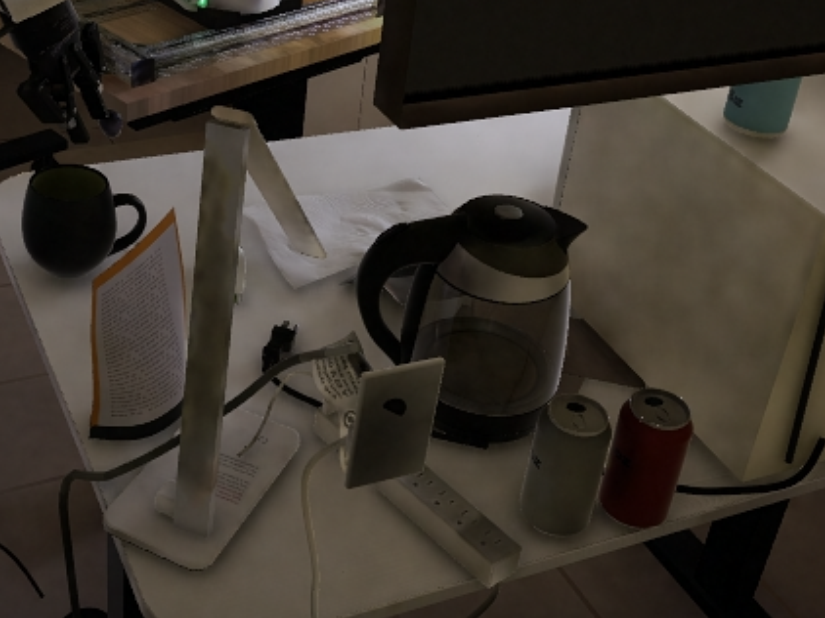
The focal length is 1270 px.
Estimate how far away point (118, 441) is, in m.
1.216
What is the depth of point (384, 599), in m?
1.074
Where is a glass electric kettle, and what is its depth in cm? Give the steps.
Location: (493, 276)
Edge pixels: (441, 422), (482, 195)
Apparent span = sqrt((482 - 441)**2 + (422 - 195)**2) = 231 px
Actual span ~ 22.9 cm
Depth = focal length * actual span / apparent span = 1270 * 22.9 / 231 = 125.9 cm
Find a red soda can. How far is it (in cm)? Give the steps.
Location: (648, 503)
Edge pixels: (625, 526), (665, 391)
Apparent span = sqrt((665 - 625)**2 + (526 - 391)**2) = 141 px
Actual span ~ 13.0 cm
Depth = focal length * actual span / apparent span = 1270 * 13.0 / 141 = 117.1 cm
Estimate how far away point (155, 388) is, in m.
1.215
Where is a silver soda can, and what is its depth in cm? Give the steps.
Location: (571, 452)
Edge pixels: (548, 533), (582, 395)
Apparent span = sqrt((582 - 548)**2 + (533 - 395)**2) = 142 px
Actual span ~ 12.9 cm
Depth = focal length * actual span / apparent span = 1270 * 12.9 / 142 = 115.4 cm
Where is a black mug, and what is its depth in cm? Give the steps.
Location: (77, 225)
Edge pixels: (21, 220), (146, 220)
Apparent span = 146 - 21 = 125 px
Actual span ~ 14.0 cm
Depth = focal length * actual span / apparent span = 1270 * 14.0 / 125 = 142.2 cm
